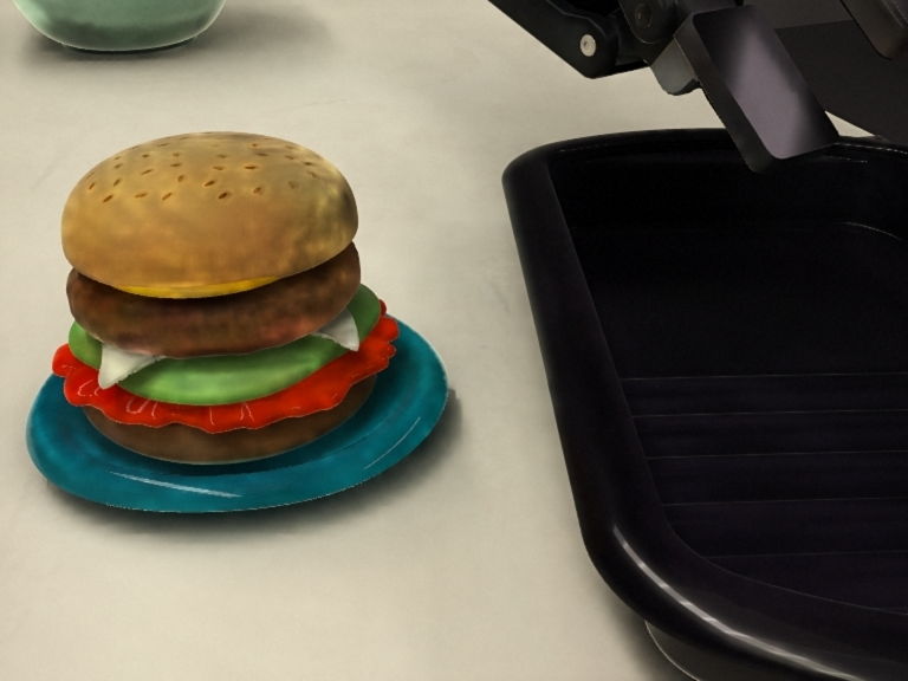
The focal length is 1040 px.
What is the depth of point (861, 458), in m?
0.244
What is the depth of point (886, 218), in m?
0.360
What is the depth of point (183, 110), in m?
0.485
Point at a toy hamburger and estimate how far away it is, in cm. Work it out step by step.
Location: (254, 268)
Edges: (218, 464), (238, 132)
Apparent span = sqrt((238 - 218)**2 + (464 - 132)**2) = 333 px
Actual span ~ 7.4 cm
Distance from the camera = focal length * actual span / apparent span = 1040 * 7.4 / 333 = 23.1 cm
